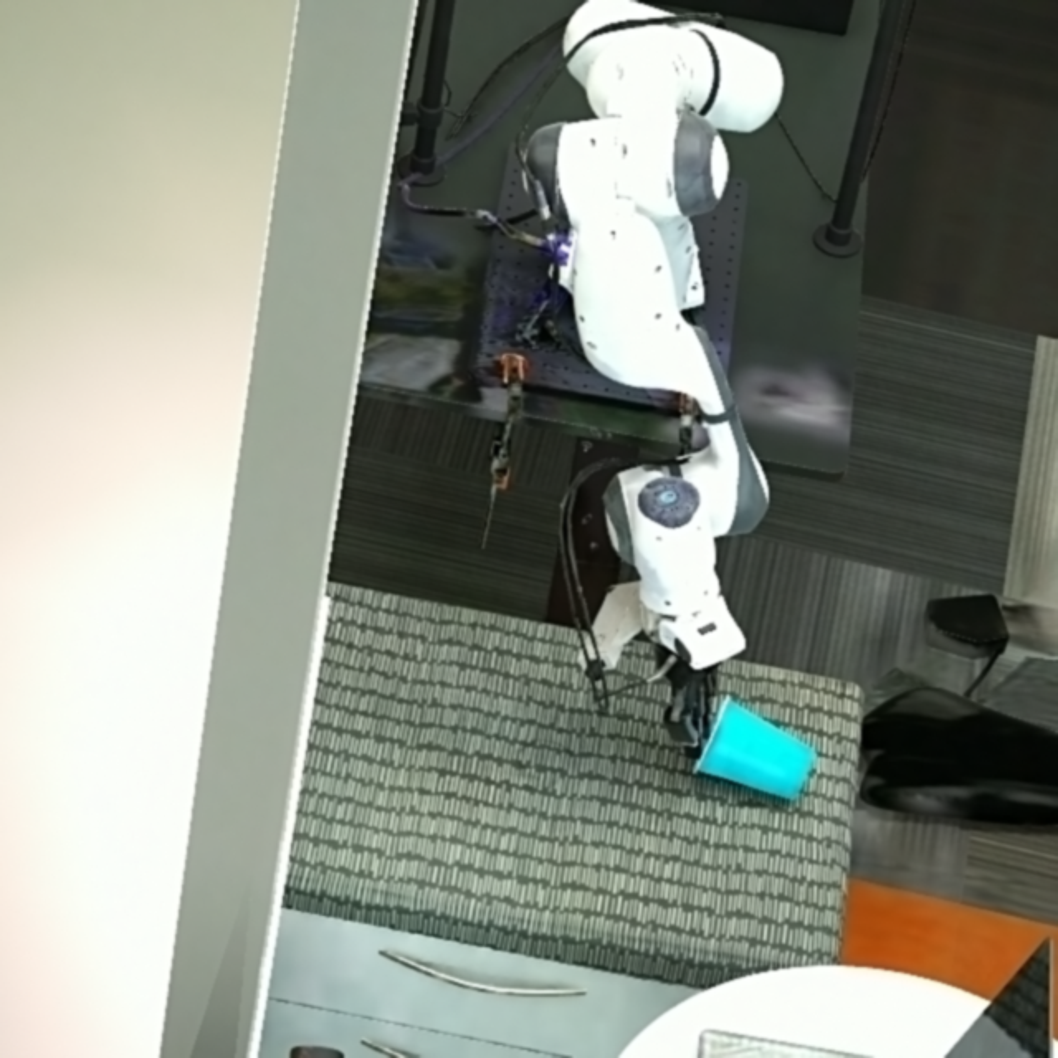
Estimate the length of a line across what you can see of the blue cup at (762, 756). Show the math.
Actual size ≈ 11.7 cm
Endpoints: (711, 734), (805, 776)
Size in pixels = √((805 − 711)² + (776 − 734)²) = 103 px
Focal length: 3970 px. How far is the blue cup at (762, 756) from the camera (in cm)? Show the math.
Distance from the camera = focal length × actual size ÷ size in pixels = 3970 × 11.7 ÷ 103 = 451.0 cm
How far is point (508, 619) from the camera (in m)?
4.63
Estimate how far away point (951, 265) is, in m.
6.22
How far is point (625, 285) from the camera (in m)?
4.17
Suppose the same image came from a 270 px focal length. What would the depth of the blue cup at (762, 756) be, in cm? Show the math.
Distance from the camera = focal length × actual size ÷ size in pixels = 270 × 11.7 ÷ 103 = 30.7 cm
